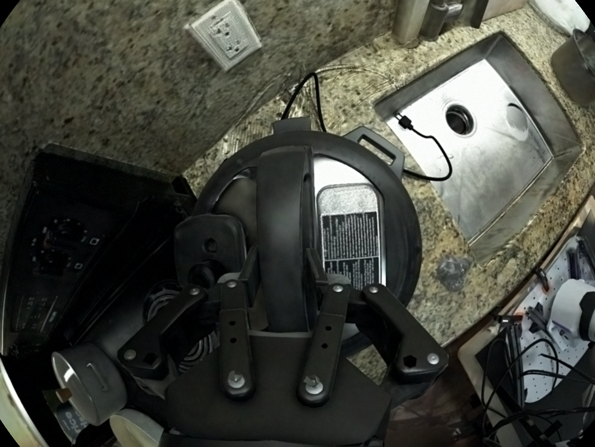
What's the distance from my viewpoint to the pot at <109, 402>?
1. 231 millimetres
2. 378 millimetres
2.
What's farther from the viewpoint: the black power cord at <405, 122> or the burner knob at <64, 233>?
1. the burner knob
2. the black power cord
2.
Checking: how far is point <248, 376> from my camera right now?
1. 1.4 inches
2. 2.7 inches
2.
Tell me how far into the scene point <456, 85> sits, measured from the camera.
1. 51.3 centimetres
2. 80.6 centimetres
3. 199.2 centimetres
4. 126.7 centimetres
1.
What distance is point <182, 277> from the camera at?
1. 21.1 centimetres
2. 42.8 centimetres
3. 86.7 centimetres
1.
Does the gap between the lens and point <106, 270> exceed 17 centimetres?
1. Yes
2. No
1.
